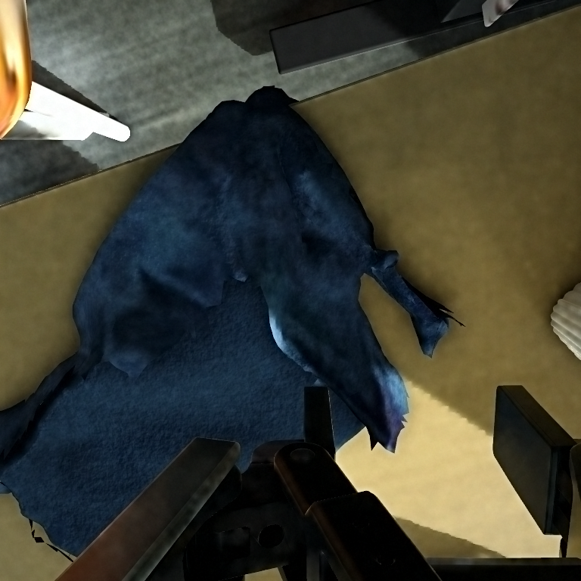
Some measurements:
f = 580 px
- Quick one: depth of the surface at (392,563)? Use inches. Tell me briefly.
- The surface at (392,563) has a depth from the camera of 3.3in.
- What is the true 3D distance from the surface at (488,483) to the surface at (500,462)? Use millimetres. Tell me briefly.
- distance from the surface at (488,483) to the surface at (500,462) is roughly 190mm
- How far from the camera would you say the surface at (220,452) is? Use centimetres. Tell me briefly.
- In this image, the depth of the surface at (220,452) is roughly 11.6cm.
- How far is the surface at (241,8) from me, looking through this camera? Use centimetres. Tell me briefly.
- The surface at (241,8) lies at roughly 97.5cm from the camera.
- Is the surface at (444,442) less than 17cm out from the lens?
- no
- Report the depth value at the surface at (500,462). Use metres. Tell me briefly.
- The camera is separated from the surface at (500,462) by 0.161m.
